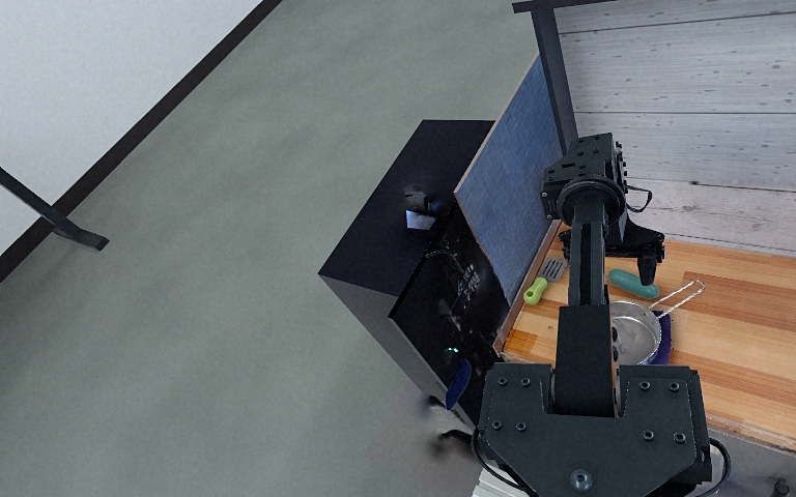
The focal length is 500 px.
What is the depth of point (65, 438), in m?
1.780
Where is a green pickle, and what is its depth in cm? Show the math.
Location: (627, 278)
Opposite edges: (608, 273), (658, 294)
Size in the image = √((658 - 608)² + (294 - 273)²) = 54 px
Real size ≈ 7.0 cm
Depth = focal length · real size / size in the image = 500 · 7.0 / 54 = 64.8 cm
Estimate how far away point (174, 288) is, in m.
2.086
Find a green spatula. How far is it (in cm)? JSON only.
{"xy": [537, 289], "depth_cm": 74.0}
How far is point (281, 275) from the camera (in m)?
1.856
